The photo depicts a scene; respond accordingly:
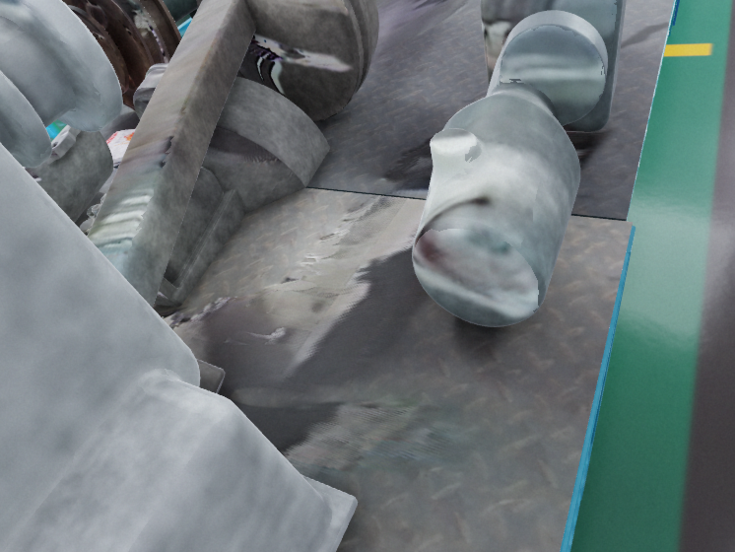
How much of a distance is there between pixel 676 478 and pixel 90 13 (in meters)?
1.383

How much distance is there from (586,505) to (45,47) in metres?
1.110

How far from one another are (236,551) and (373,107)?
27.11 inches

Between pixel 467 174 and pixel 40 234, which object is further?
pixel 467 174

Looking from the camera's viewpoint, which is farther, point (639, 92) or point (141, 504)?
point (639, 92)

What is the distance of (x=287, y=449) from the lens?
43.0cm

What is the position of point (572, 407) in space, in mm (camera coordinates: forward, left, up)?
(389, -166, -107)

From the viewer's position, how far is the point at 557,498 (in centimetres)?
34.7

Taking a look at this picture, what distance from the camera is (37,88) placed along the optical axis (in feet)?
1.146

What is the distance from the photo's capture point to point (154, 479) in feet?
0.723

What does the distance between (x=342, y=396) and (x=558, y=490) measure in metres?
0.197

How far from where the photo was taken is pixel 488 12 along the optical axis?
56.0 centimetres

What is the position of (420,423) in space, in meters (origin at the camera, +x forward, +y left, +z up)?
(0.415, -0.045, -0.126)

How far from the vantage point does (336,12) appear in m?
0.664

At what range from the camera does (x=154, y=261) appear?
1.634 ft

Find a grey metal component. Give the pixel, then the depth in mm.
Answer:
[517,133], 415 mm

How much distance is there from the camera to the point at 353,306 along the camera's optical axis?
526 mm

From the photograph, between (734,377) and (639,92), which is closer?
(639,92)
